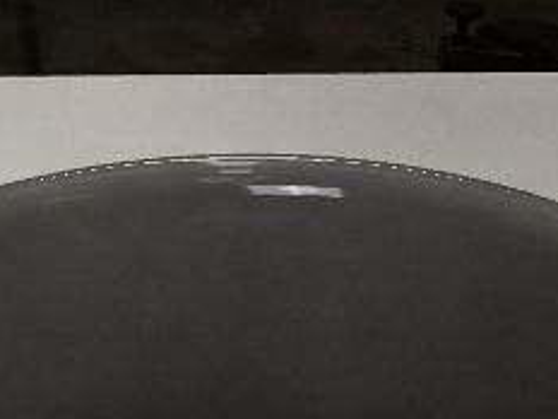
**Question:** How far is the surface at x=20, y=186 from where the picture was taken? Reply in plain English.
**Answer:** From where the picture was taken, the surface at x=20, y=186 is about 95 mm away.

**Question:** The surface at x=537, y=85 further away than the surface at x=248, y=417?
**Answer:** yes

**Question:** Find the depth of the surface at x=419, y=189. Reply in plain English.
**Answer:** Along the camera's viewing axis, the surface at x=419, y=189 is 99 mm out.

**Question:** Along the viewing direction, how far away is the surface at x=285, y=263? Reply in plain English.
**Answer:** Relative to the camera, the surface at x=285, y=263 sits at a depth of 106 mm.

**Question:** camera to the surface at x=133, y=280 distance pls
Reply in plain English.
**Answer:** Judging by eye, the surface at x=133, y=280 is 103 mm from the camera.

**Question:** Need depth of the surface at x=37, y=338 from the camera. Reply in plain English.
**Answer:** In this image, the depth of the surface at x=37, y=338 is roughly 99 mm.

